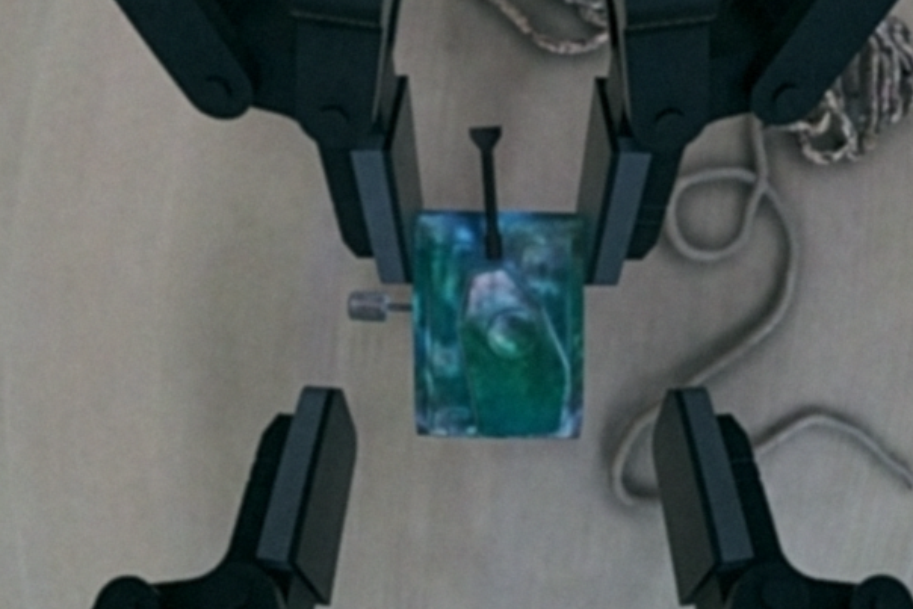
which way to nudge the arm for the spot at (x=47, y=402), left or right left
